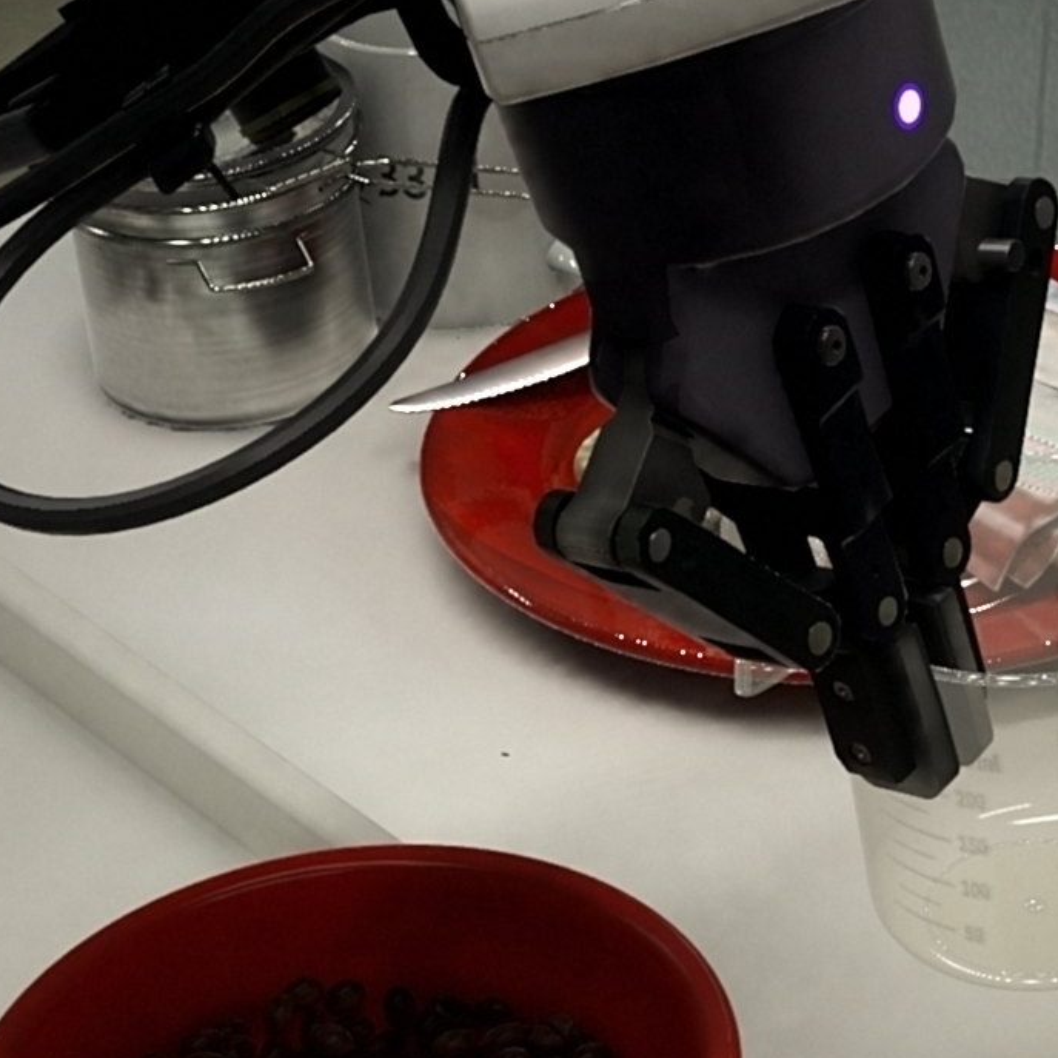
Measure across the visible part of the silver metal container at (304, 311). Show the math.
Real size: about 8.9 cm
Opposite edges: (88, 334), (370, 291)
Apparent size = sqrt((370 - 88)^2 + (334 - 291)^2) = 285 px
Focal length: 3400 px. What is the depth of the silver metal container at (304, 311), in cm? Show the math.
Distance from the camera = focal length * real size / apparent size = 3400 * 8.9 / 285 = 106.2 cm
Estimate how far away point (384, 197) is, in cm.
108.2
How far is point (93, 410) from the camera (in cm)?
107.4
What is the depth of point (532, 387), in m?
1.03
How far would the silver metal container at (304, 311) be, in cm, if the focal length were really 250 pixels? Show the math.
Distance from the camera = focal length * real size / apparent size = 250 * 8.9 / 285 = 7.8 cm
